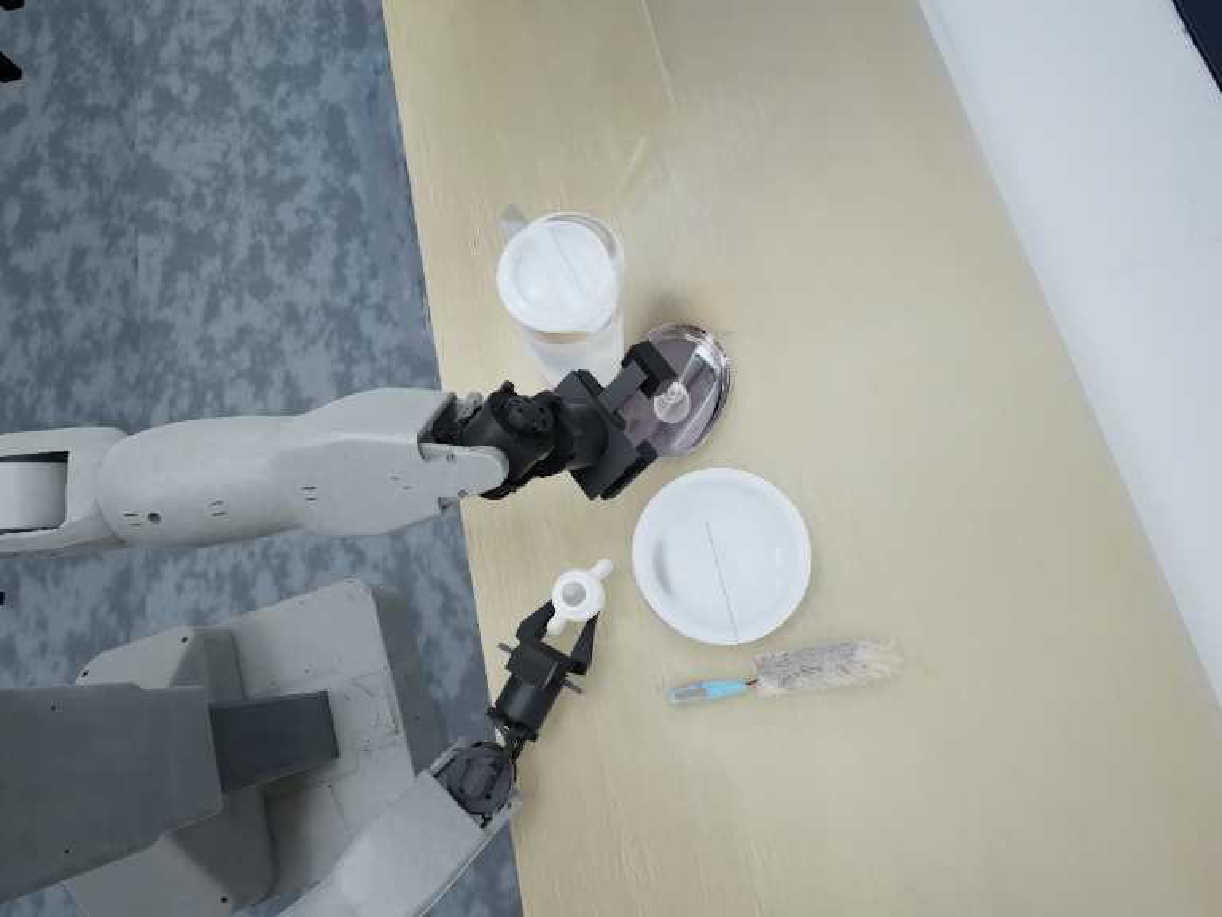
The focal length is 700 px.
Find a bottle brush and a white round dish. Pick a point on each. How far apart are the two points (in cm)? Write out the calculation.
Bottle brush: at (871, 663), depth ~ 76.7 cm
White round dish: at (688, 604), depth ~ 82.0 cm
Offset across the image ~ 20.3 cm
Depth offset = 82.0 - 76.7 = 5.3 cm
Straight-line distance = sqrt(offset across the image**2 + depth offset**2) = sqrt(20.3**2 + 5.3**2) = 21.0 cm
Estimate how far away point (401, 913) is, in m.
0.610
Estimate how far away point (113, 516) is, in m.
0.542
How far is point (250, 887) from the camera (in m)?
1.149
